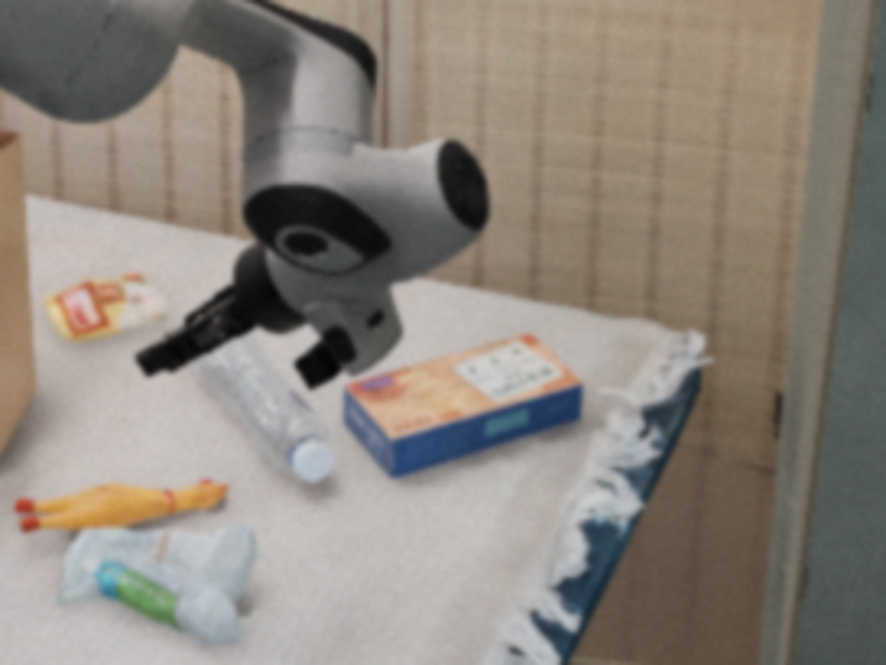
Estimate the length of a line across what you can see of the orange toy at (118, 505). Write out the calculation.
Real span: about 16.2 cm
Edges: (36, 512), (220, 497)
Span in pixels = sqrt((220 - 36)^2 + (512 - 497)^2) = 185 px
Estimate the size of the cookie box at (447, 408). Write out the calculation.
Real span: about 21.4 cm
Edges: (354, 435), (574, 373)
Span in pixels = sqrt((574 - 354)^2 + (435 - 373)^2) = 229 px
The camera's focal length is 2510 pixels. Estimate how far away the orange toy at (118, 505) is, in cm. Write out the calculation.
Depth = focal length * real span / span in pixels = 2510 * 16.2 / 185 = 219.8 cm
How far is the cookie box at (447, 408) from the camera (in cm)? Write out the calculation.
Depth = focal length * real span / span in pixels = 2510 * 21.4 / 229 = 234.6 cm
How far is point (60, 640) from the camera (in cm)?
206.6
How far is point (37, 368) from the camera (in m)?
2.42
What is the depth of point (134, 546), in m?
2.13
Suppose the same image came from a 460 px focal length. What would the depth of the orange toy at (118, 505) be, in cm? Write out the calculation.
Depth = focal length * real span / span in pixels = 460 * 16.2 / 185 = 40.3 cm
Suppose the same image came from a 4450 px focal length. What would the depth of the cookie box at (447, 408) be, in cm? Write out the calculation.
Depth = focal length * real span / span in pixels = 4450 * 21.4 / 229 = 415.9 cm
